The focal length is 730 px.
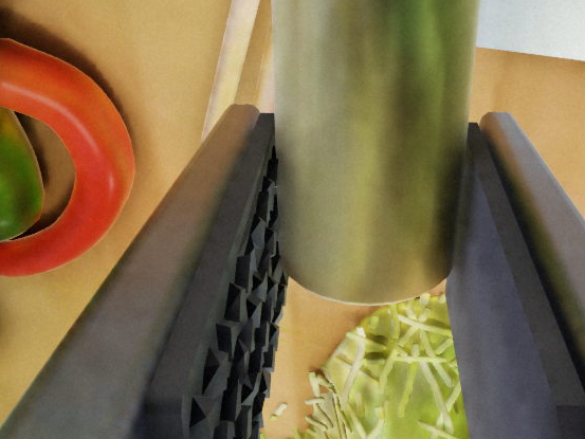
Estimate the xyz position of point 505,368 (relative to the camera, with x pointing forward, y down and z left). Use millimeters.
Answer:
(55, 12, -16)

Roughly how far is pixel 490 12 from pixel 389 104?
104 millimetres

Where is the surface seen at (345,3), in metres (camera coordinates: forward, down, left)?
(0.063, -0.019, -0.005)

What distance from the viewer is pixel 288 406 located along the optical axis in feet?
0.883

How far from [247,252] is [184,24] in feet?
0.442

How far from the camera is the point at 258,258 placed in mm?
72

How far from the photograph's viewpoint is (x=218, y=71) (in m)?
0.186

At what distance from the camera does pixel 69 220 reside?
0.217 m

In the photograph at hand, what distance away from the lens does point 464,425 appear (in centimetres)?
22.4

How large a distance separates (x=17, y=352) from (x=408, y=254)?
24.1cm

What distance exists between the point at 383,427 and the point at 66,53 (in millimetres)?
144

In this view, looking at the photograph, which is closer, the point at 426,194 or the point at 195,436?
the point at 195,436

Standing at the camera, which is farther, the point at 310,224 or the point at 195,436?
the point at 310,224

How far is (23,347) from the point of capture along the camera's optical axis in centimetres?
28.1

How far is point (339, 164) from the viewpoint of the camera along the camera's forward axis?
7.0 cm

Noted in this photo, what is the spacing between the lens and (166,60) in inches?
7.56

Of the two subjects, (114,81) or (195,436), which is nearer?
(195,436)

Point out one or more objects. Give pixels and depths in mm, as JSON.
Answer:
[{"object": "curved red chilli", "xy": [26, 69], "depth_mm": 184}]
